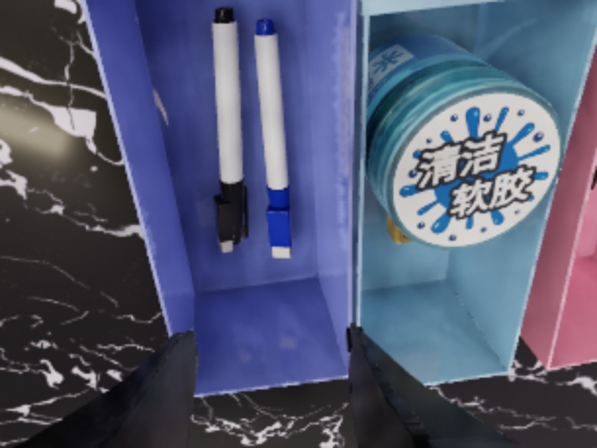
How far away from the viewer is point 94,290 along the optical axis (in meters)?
0.278

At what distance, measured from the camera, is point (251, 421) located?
35.3 cm

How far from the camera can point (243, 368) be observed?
0.788 ft

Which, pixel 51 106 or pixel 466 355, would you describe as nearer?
pixel 51 106

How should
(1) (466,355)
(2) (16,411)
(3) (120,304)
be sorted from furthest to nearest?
(2) (16,411)
(3) (120,304)
(1) (466,355)

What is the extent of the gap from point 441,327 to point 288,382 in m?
0.091

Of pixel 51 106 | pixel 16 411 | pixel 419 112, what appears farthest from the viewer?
pixel 16 411

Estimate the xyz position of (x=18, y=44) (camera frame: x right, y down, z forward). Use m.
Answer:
(-0.112, -0.072, 0.211)

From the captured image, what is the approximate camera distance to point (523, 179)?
0.626 feet

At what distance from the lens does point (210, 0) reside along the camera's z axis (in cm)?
21.3

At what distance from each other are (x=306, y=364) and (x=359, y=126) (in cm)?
11.6

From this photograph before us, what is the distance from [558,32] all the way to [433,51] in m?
0.041

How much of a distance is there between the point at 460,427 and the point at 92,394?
11.31 inches

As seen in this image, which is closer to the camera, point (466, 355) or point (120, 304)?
point (466, 355)

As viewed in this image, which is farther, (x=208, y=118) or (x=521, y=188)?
(x=208, y=118)

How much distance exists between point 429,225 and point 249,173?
96 mm

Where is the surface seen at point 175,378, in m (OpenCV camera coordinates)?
(-0.029, 0.037, 0.124)

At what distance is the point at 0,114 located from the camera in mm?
224

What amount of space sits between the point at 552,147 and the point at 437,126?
0.043 m

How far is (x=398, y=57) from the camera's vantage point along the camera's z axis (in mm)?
211

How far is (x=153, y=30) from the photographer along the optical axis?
21.6cm

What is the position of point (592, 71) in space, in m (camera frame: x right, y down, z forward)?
(0.098, -0.051, 0.187)

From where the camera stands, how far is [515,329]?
0.238m
